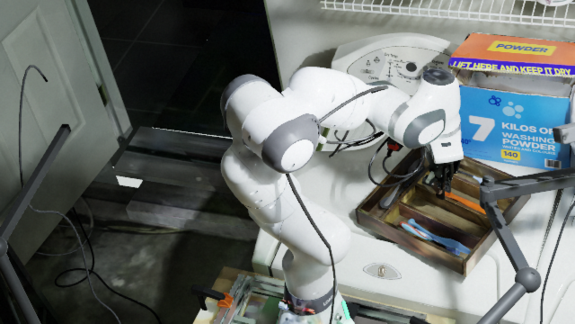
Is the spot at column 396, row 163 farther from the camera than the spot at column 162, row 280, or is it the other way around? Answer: the spot at column 162, row 280
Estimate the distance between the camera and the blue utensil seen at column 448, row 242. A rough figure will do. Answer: about 2.2 m
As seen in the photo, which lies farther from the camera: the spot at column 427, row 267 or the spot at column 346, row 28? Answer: the spot at column 346, row 28
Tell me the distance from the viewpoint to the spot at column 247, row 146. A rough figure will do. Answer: about 1.8 m
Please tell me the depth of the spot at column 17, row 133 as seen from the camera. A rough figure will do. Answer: about 3.2 m
